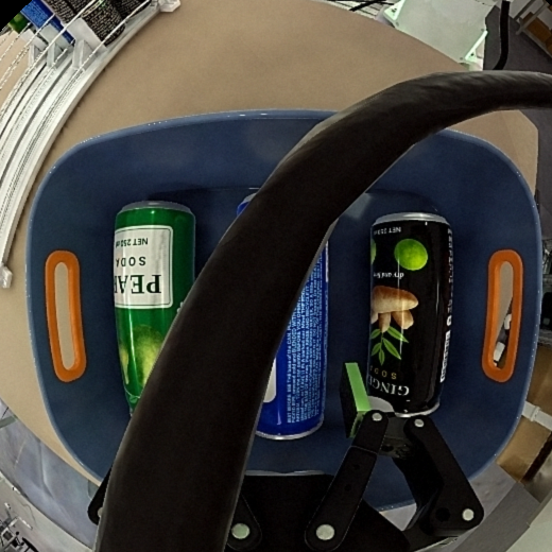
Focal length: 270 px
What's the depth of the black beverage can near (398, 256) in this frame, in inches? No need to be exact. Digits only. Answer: 5
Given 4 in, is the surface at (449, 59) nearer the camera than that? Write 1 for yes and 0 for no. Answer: 0
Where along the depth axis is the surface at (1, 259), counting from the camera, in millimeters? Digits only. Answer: 185
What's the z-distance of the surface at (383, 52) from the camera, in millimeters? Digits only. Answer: 181
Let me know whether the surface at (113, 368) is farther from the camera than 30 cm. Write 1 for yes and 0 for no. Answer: 0
